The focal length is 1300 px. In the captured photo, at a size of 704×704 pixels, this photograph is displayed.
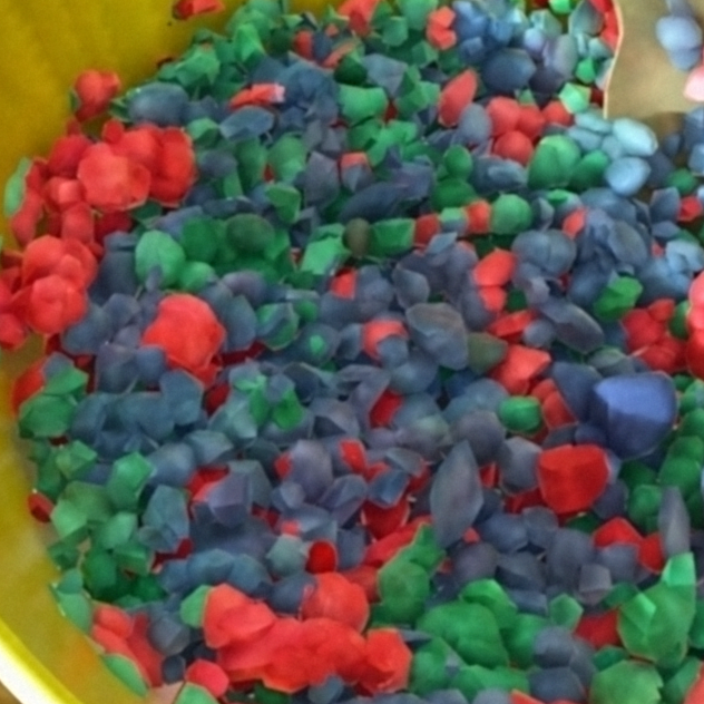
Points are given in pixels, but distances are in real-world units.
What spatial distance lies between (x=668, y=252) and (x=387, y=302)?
0.124 ft

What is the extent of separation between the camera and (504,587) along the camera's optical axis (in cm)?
14.3

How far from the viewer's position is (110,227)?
0.165 meters

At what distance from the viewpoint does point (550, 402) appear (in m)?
0.158

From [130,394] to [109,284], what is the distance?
0.063 ft

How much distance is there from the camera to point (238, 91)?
0.179m

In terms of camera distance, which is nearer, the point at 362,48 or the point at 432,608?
the point at 432,608

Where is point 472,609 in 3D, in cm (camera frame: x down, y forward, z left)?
(2.7, 13.4, -1.3)

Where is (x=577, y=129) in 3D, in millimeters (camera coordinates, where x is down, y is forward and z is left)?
(-31, 189, -31)

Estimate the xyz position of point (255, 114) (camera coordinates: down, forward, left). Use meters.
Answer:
(-0.030, 0.168, 0.012)

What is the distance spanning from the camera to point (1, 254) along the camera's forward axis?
0.155 meters

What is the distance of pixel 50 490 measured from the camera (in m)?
0.139

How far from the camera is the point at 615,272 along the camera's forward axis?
0.172 m

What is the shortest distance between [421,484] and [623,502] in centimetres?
2.3

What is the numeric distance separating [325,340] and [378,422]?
0.040ft

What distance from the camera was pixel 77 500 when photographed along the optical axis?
13.4 centimetres

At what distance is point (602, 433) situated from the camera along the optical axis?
149mm
